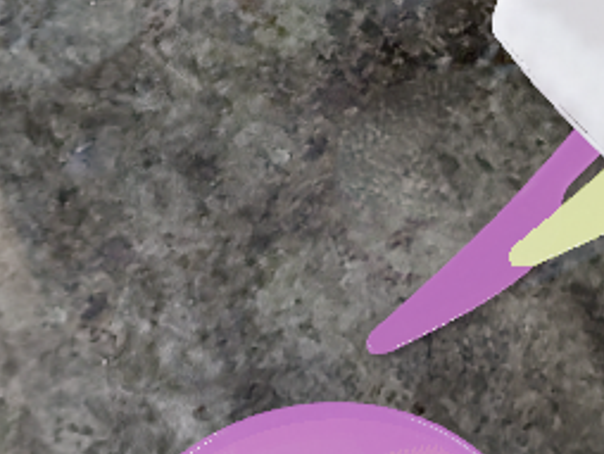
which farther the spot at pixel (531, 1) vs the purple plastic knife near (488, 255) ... purple plastic knife near (488, 255)
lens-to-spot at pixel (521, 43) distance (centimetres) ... 43.4
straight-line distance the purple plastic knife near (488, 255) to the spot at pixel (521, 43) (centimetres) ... 36.2
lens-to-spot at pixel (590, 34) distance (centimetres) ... 42.8
